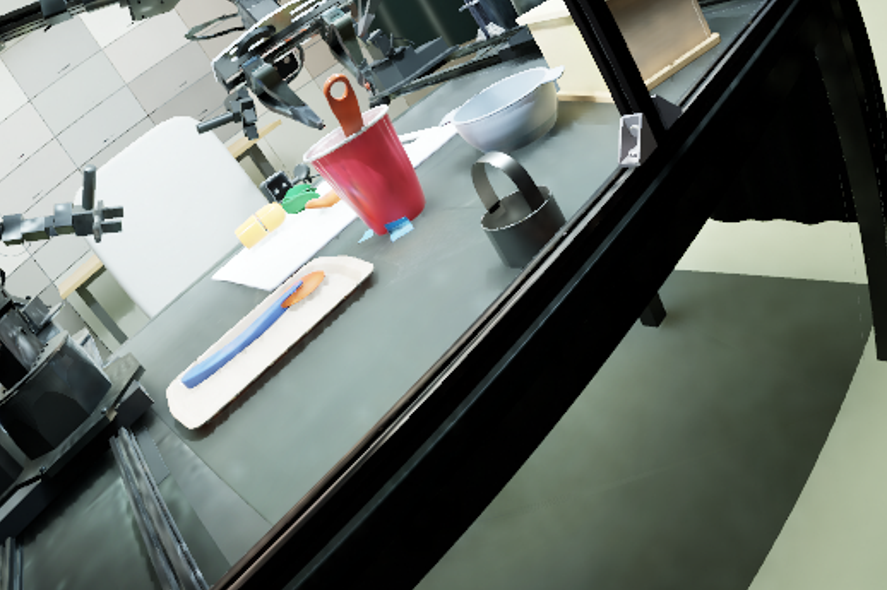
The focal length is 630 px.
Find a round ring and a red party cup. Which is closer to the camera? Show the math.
Round ring: at (507, 231), depth ≈ 41.6 cm
Red party cup: at (375, 190), depth ≈ 60.6 cm
Depths: 41.6 < 60.6
Answer: round ring
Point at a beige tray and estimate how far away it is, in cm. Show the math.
Position in the image: (273, 344)
Endpoints: (175, 417), (352, 257)
Size in the image = √((352 - 175)² + (417 - 257)²) = 239 px
Real size ≈ 22.6 cm
Distance = focal length × real size / size in the image = 630 × 22.6 / 239 = 59.6 cm
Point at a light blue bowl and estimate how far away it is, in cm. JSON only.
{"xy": [535, 106], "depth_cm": 59.7}
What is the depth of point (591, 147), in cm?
53.4
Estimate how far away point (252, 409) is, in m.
0.487
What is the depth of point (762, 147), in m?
1.007
